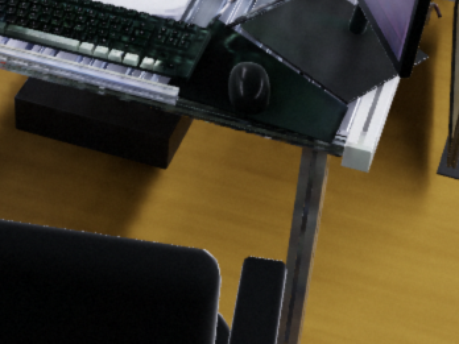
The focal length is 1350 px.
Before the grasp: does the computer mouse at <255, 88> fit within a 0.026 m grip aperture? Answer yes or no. No.
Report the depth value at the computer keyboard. 2.02 m.
